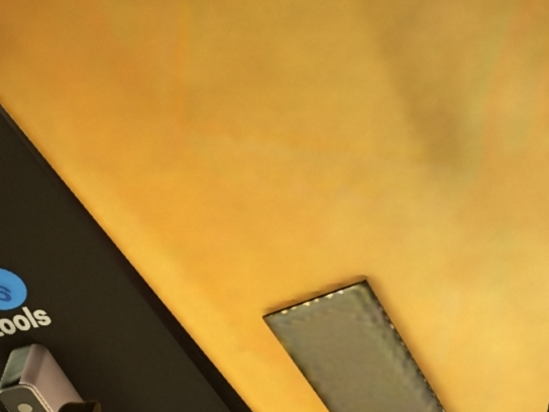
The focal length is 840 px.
How far from the camera would you say point x=348, y=337 is (centimetres)? Roughly is fine.
20 centimeters
is point x=34, y=240 more distant from the lens than point x=237, y=403
no
What's the range from the camera to point x=176, y=355 (centimetres)? Roughly is fine.
38 centimeters
Please determine how far apart point x=39, y=350 and point x=348, y=337 are. Use centimetres. Roughly is fine.
21 centimeters
How far away from the viewer does point x=10, y=277 sit (centimetres)? Roughly is fine.
35 centimeters
